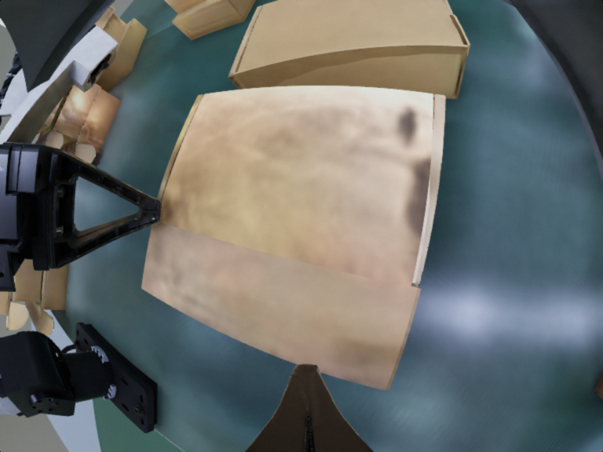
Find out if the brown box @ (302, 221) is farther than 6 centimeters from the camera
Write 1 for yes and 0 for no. 1
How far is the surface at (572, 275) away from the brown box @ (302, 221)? 20.9 centimeters
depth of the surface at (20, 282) 24.2 centimeters
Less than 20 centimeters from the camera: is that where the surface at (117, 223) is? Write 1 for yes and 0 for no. 1
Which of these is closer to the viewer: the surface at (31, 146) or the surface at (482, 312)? The surface at (31, 146)
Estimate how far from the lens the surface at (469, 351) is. 13.8 centimeters
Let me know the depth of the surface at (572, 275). 11.6 centimeters
